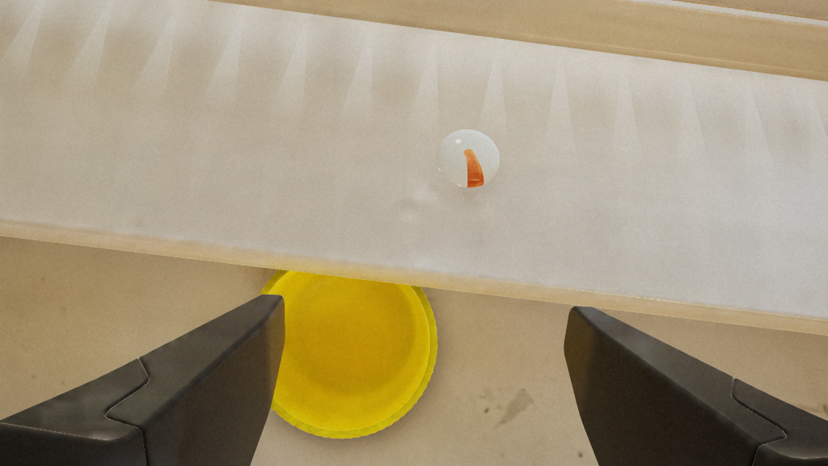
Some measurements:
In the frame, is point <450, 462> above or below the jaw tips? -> below
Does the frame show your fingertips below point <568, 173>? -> yes
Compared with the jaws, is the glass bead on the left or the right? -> right
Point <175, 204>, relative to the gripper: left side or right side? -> left
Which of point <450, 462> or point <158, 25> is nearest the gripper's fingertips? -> point <450, 462>
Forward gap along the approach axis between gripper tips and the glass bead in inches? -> 2.1
